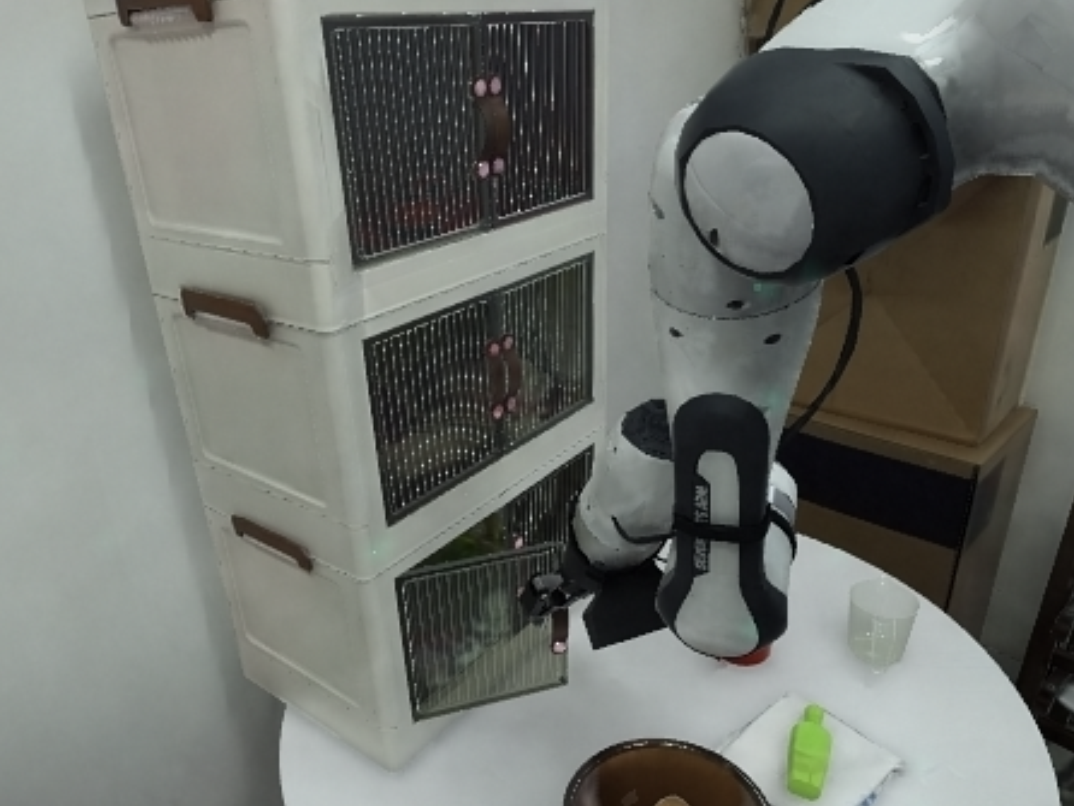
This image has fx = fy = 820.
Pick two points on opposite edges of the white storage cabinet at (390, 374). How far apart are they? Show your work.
Real size: about 53.9 cm
Edge pixels: (173, 373), (606, 376)
Size in pixels = sqrt((606 - 173)^2 + (376 - 373)^2) = 433 px
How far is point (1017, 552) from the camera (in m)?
1.88
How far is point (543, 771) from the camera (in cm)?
94.3
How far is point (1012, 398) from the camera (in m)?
1.63
